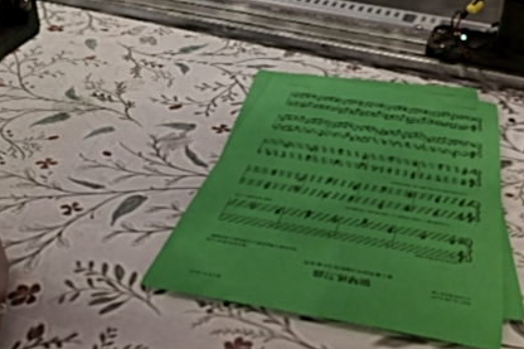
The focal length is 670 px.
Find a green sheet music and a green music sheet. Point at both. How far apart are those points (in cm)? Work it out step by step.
Green sheet music: pixel (406, 253), depth ~ 42.4 cm
Green music sheet: pixel (509, 297), depth ~ 39.8 cm
Gap across the image ~ 6.3 cm
Depth gap = 42.4 - 39.8 = 2.6 cm
Distance = sqrt(gap across the image**2 + depth gap**2) = sqrt(6.3**2 + 2.6**2) = 6.8 cm
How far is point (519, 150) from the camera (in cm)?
55.0
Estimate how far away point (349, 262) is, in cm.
41.3
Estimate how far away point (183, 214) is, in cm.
44.3
